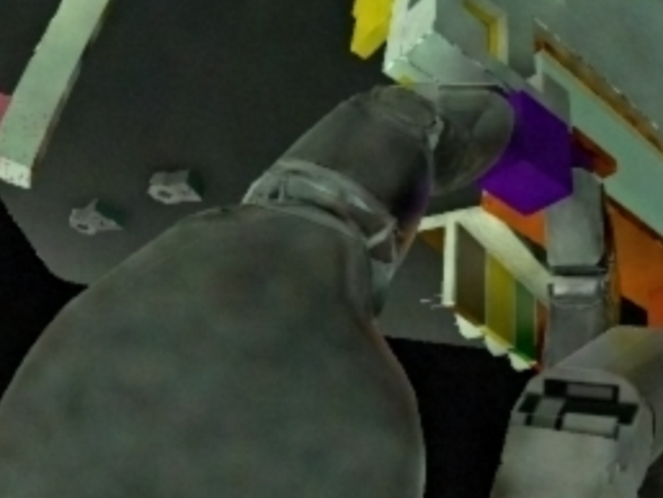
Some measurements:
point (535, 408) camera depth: 2.6 in.
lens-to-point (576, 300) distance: 5.1 in.
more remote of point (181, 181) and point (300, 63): Point (181, 181).
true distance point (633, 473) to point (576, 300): 3.0 in.
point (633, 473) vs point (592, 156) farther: Point (592, 156).
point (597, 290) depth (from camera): 5.1 in.
